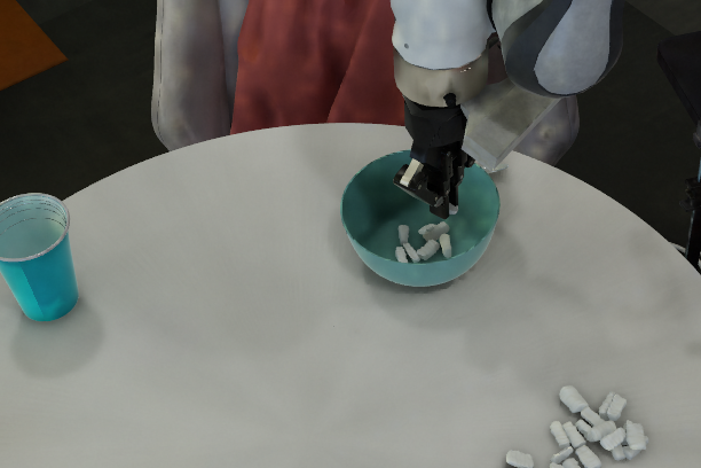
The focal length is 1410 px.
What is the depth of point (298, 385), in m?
1.433
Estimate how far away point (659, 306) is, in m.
1.469
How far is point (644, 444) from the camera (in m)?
1.338
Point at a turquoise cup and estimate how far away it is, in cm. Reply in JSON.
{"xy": [26, 248], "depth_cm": 151.8}
